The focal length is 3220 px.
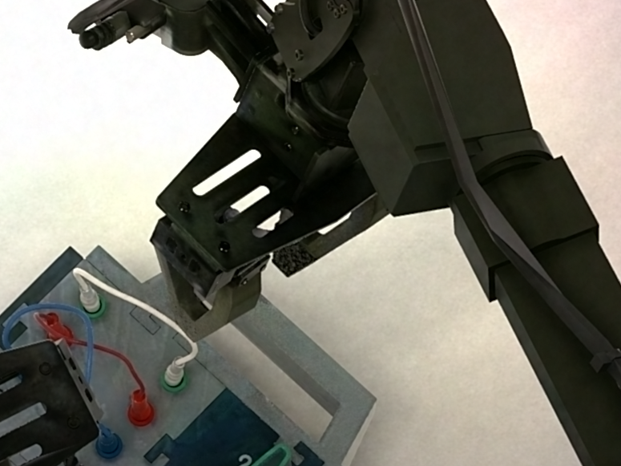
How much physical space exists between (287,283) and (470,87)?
491 millimetres

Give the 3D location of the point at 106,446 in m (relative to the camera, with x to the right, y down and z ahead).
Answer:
(-0.100, 0.105, 1.578)

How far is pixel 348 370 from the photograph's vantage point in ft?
5.532

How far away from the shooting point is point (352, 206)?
4.448 feet

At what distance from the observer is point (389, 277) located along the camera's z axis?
1.704m

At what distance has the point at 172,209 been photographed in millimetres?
1324

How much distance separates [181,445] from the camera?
5.213ft

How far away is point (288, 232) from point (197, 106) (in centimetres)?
41.0

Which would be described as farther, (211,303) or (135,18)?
(211,303)

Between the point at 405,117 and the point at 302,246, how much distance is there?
25.1 centimetres

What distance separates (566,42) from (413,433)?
237mm

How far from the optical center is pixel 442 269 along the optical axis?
1.706 meters

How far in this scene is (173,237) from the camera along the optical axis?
4.360 ft

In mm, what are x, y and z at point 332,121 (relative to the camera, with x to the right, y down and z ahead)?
(9, -45, 1316)

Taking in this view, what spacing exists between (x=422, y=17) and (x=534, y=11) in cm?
52.4

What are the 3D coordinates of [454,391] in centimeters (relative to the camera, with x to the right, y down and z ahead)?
(7.5, 8.2, 168.2)

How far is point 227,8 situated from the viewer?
1.350m

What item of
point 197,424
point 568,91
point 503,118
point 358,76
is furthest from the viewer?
point 568,91

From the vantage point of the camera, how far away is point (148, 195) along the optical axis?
172.1cm

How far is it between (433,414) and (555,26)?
9.11 inches

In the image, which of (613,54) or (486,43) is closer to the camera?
(486,43)

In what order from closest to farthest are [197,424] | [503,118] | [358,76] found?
[503,118] → [358,76] → [197,424]

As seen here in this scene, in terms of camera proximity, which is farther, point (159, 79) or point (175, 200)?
point (159, 79)
